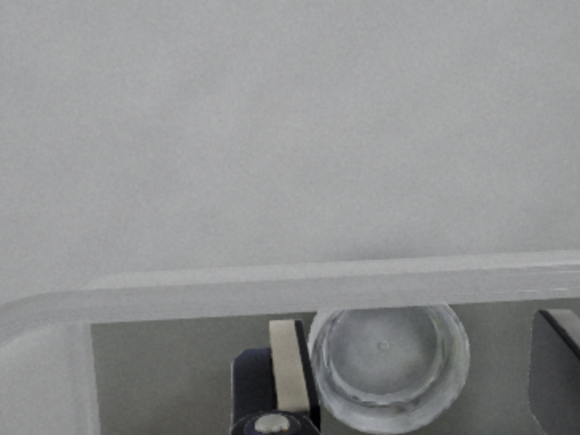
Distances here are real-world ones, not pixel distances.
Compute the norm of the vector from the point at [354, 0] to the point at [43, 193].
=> 2.9 inches
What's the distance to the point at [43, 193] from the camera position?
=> Somewhere near 6.7 inches.
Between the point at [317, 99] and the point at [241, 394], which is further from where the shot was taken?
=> The point at [317, 99] sits farther back.
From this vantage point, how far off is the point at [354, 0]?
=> The camera is 6.4 inches from the point at [354, 0].
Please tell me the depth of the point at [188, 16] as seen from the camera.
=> 6.4 inches from the camera.
